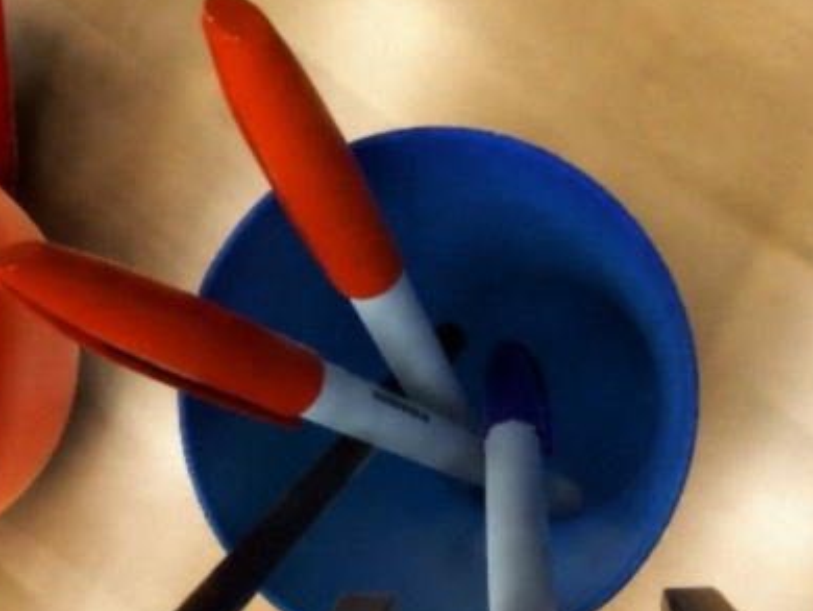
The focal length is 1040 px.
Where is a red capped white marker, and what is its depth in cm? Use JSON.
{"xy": [388, 322], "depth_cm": 17.5}
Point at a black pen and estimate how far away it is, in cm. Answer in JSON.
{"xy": [257, 559], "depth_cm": 15.5}
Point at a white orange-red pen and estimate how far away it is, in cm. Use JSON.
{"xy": [347, 403], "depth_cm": 17.6}
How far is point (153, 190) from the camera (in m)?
0.270
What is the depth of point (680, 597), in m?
0.116
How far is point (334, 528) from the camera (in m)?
0.192
